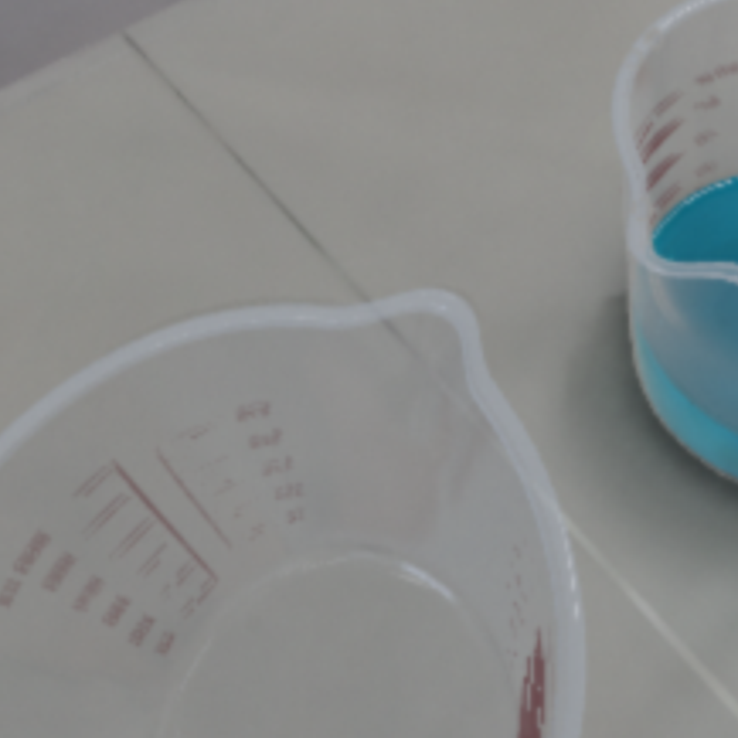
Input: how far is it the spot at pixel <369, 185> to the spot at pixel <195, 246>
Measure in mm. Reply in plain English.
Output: Best guess: 58 millimeters.
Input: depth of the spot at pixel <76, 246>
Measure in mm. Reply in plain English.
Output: 269 millimeters from the camera.
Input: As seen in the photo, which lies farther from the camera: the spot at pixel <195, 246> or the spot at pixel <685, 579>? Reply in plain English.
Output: The spot at pixel <195, 246> sits farther back.
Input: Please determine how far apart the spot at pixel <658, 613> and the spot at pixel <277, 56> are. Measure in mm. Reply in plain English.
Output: 232 millimeters or so.
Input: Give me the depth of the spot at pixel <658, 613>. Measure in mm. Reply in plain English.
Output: Around 181 millimeters.
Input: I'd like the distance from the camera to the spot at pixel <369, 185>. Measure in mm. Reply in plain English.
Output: Maybe 259 millimeters.
